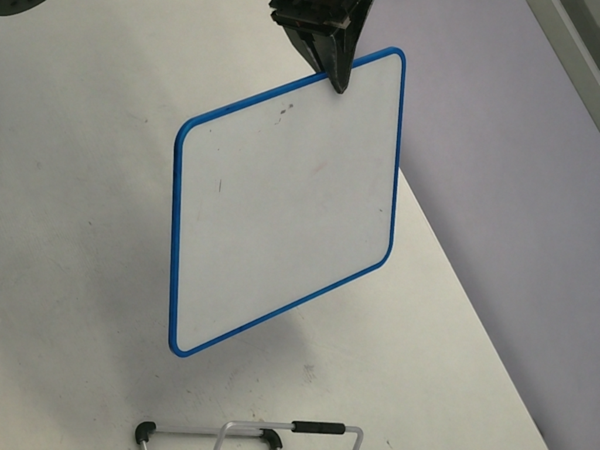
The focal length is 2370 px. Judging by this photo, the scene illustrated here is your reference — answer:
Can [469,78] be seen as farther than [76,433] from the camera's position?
Yes

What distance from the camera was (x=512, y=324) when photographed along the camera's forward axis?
241.6 cm

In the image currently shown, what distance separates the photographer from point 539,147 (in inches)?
93.10

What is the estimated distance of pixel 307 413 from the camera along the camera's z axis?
2210mm

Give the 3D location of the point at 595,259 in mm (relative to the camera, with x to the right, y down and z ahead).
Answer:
(290, 34, 2332)

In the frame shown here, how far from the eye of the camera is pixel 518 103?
2378 mm

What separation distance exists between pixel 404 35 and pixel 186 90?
262 millimetres

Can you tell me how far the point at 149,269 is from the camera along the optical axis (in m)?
2.188

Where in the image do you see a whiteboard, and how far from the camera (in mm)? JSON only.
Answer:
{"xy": [266, 232], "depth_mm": 2018}

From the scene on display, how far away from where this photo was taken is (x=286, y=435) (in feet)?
7.146

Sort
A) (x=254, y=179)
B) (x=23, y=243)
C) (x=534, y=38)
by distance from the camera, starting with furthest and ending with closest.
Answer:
(x=534, y=38), (x=23, y=243), (x=254, y=179)

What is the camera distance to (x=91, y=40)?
90.84 inches

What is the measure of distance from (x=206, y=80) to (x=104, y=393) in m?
0.427

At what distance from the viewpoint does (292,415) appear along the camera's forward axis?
219.6 centimetres

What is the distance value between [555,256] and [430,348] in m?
0.155

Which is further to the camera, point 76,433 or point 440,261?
point 440,261

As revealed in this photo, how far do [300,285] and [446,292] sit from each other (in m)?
0.374

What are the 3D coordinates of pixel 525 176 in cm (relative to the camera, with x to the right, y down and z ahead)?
(22.7, -4.9, 238.2)
